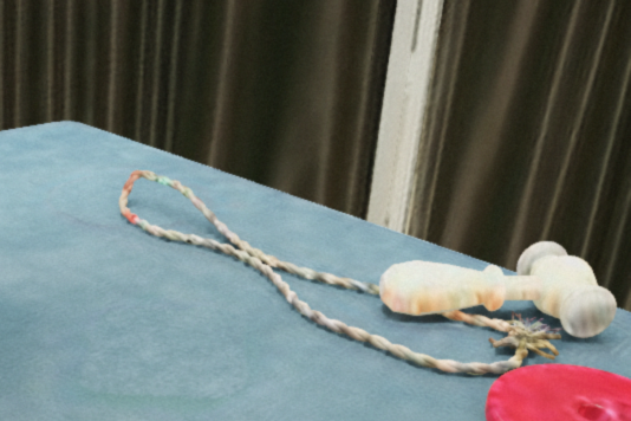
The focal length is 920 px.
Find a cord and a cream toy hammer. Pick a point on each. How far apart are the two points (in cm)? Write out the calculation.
Cord: pixel (533, 334), depth ≈ 50.6 cm
Cream toy hammer: pixel (560, 296), depth ≈ 52.2 cm
Gap across the image ≈ 2.9 cm
Depth gap = 52.2 − 50.6 = 1.6 cm
Total distance = √(gap across the image² + depth gap²) = √(2.9² + 1.6²) = 3.3 cm
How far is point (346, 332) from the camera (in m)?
0.499
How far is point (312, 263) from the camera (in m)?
0.596
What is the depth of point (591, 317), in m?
0.512
